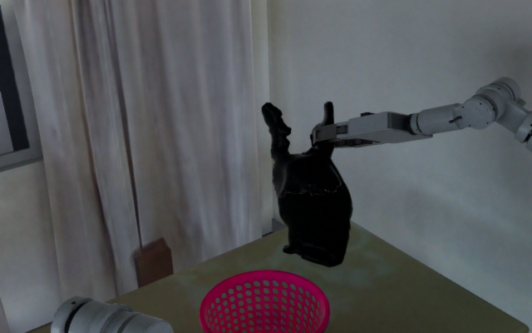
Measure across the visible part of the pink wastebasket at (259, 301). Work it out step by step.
True size ≈ 27.6 cm
Opposite edges: (202, 301), (328, 301)
Apparent size = 328 - 202 = 126 px
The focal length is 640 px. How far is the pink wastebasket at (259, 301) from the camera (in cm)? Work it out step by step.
Distance = focal length · true size / apparent size = 640 · 27.6 / 126 = 140.2 cm
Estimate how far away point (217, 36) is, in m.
2.587
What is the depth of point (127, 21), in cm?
235.0
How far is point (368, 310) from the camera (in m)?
1.748
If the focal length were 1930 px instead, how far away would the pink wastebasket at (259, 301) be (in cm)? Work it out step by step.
Distance = focal length · true size / apparent size = 1930 · 27.6 / 126 = 422.8 cm
